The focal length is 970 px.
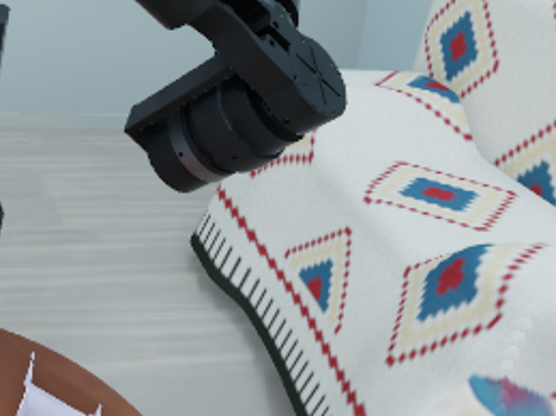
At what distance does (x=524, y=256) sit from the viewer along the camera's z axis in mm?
1374

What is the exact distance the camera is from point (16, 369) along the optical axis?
2.648ft

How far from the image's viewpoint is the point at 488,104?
2073 millimetres

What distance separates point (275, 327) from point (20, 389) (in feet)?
3.810

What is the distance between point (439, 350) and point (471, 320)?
6.2 cm

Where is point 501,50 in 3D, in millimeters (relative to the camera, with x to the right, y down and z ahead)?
(448, -325, 2044)

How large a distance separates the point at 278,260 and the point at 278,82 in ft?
4.458

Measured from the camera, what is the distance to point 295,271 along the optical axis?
1936mm

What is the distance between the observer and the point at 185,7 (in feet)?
1.993

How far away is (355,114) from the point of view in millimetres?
2049

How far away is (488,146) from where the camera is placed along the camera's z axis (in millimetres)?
2064

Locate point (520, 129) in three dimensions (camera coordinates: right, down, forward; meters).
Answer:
(0.465, -0.157, 1.974)

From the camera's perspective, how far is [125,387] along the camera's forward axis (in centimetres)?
182.7

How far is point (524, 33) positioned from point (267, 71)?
143.4cm

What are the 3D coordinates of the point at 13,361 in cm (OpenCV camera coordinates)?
(-22.7, 13.2, 81.8)

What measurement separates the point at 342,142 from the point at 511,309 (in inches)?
31.20

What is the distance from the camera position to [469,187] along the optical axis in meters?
1.908
